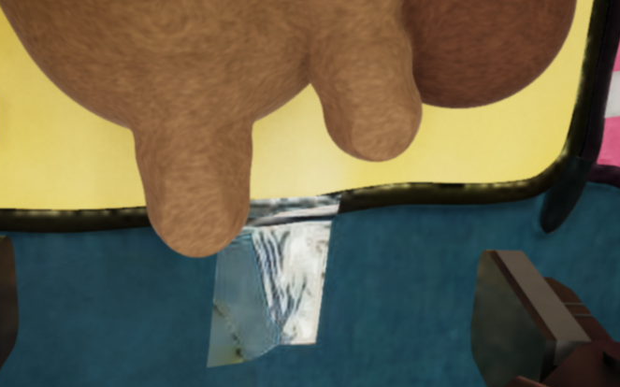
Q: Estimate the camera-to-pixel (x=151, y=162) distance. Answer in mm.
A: 240 millimetres
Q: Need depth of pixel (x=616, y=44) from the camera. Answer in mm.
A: 372 millimetres
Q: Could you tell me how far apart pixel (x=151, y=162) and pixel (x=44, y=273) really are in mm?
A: 138 millimetres
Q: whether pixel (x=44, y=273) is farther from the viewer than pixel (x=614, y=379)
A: Yes
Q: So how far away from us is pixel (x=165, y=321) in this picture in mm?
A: 370 millimetres
